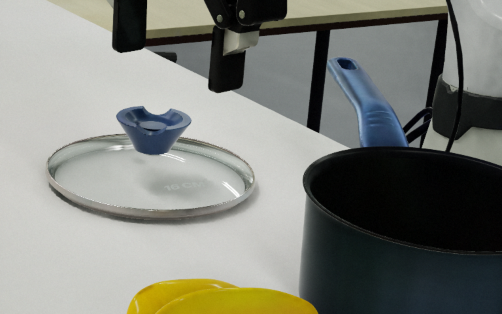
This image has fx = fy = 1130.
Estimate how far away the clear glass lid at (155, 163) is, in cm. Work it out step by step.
Real size ≈ 16.9 cm
Edges: (51, 154), (253, 172)
Size in the image = √((253 − 51)² + (172 − 154)²) = 203 px
Distance = focal length × real size ÷ size in the image = 1130 × 16.9 ÷ 203 = 94.1 cm
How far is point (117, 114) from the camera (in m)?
0.916
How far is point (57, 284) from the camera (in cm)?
75.1
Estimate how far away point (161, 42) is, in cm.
165.6
